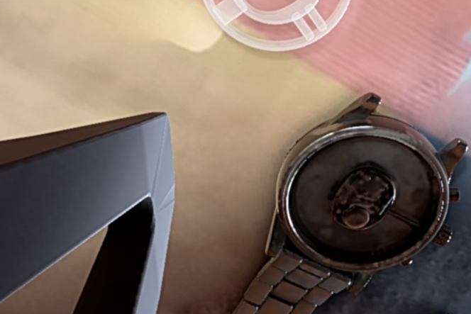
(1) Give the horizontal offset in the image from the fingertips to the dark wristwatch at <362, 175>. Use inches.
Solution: Right 0.4 inches.
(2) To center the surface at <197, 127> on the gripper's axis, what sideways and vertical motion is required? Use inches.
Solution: Left 1.3 inches, then down 1.2 inches.
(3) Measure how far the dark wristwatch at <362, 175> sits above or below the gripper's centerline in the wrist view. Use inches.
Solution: Down 1.5 inches.
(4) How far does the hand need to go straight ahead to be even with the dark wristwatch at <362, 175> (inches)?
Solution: Approx. 2.2 inches.
